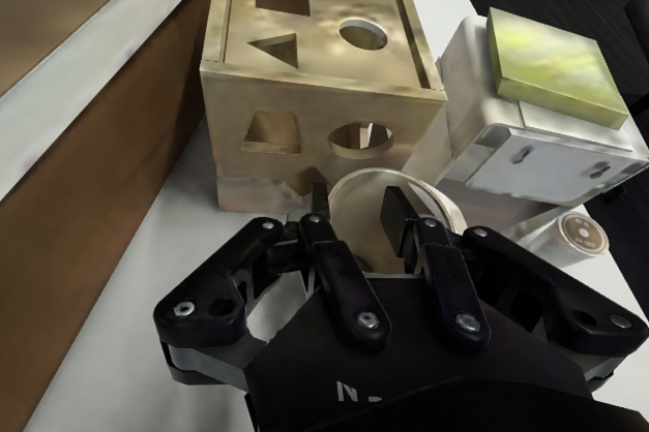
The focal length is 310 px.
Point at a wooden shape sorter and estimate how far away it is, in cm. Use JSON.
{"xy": [258, 27], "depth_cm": 19.2}
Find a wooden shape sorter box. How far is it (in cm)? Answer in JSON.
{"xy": [300, 125], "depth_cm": 19.5}
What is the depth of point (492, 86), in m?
0.20
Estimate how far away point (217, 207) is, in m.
0.29
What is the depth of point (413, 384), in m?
0.07
